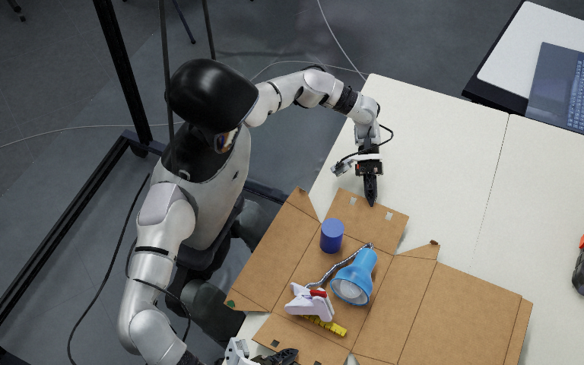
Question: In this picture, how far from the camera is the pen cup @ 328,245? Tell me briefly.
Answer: I'd estimate 1.17 metres.

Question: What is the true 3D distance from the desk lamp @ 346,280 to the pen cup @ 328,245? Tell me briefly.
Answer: Estimated: 0.12 metres.

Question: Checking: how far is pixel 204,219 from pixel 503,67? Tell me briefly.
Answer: My estimate is 1.32 metres.

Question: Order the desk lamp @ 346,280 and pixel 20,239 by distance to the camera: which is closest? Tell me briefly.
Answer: Closer: the desk lamp @ 346,280

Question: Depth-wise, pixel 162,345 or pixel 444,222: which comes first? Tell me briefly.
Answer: Pixel 162,345 is in front.

